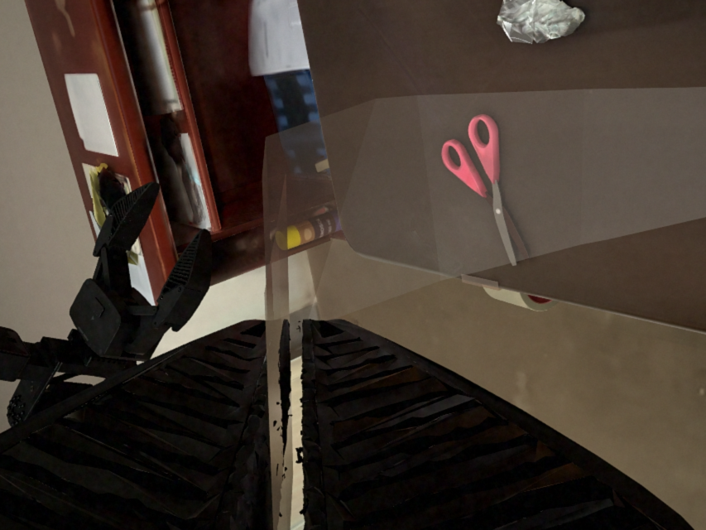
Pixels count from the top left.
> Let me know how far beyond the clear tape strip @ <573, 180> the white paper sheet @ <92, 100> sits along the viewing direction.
4.5 ft.
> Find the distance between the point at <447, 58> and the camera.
2.2 ft.
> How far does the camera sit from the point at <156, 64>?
5.4 ft.
